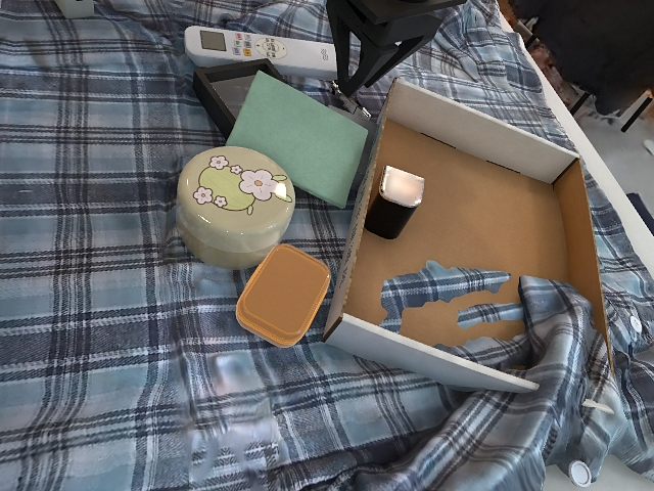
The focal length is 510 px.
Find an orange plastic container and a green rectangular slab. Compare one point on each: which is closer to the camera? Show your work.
Orange plastic container: pixel (296, 299), depth ≈ 31.6 cm
Green rectangular slab: pixel (311, 149), depth ≈ 37.7 cm
Compare the depths: 31.6 < 37.7
Closer to the camera: orange plastic container
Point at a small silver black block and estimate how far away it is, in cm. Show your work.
Pixel: (388, 217)
Edge pixels: (377, 235), (408, 173)
Apparent size = √((408 − 377)² + (235 − 173)²) = 69 px
Actual size ≈ 5.1 cm
Depth = focal length × actual size / apparent size = 510 × 5.1 / 69 = 37.7 cm
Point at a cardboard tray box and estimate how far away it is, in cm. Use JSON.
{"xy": [482, 210], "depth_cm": 44.0}
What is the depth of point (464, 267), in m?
0.397
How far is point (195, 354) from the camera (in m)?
0.294
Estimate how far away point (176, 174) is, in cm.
36.5
